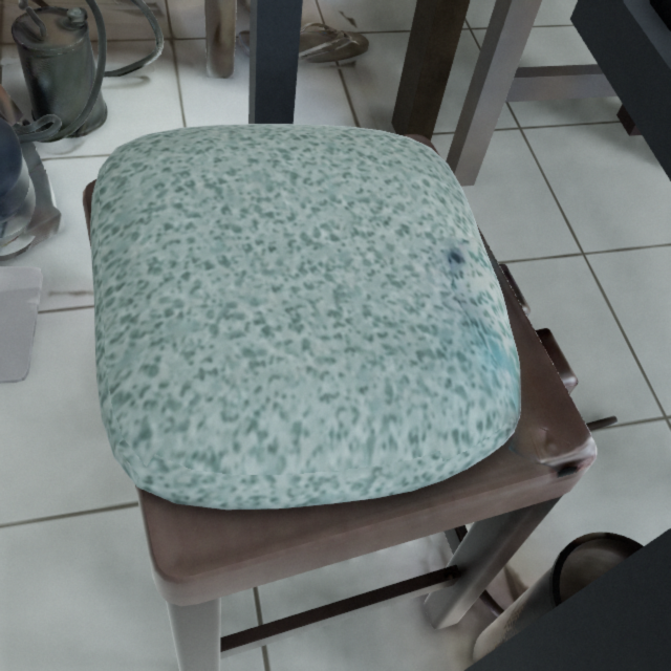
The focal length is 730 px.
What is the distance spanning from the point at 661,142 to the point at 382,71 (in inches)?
54.14

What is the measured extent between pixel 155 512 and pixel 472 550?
1.095 ft

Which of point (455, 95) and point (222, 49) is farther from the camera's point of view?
point (455, 95)

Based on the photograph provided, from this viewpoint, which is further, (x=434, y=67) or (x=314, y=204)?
(x=434, y=67)

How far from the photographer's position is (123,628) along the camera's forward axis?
32.06 inches

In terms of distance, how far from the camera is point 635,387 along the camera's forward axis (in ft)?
3.509

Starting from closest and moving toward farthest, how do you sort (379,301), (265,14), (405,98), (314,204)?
(379,301) → (314,204) → (265,14) → (405,98)

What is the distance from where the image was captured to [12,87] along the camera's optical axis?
4.186ft

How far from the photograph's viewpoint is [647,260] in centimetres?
121.3

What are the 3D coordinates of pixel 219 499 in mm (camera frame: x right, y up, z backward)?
(-68, -96, -428)

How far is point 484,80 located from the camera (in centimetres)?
107.7

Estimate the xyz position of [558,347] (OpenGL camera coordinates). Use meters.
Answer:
(0.167, -0.009, -0.550)

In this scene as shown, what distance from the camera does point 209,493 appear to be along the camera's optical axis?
0.426 m

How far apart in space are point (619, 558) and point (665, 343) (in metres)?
0.570

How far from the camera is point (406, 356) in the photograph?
45.9cm

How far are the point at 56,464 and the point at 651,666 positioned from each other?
0.850 m

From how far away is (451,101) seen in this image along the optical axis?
1.387m

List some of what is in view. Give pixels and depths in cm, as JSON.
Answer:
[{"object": "shoe", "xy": [327, 40], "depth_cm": 142.5}, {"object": "speckled green cushion", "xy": [228, 366], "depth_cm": 44.0}]
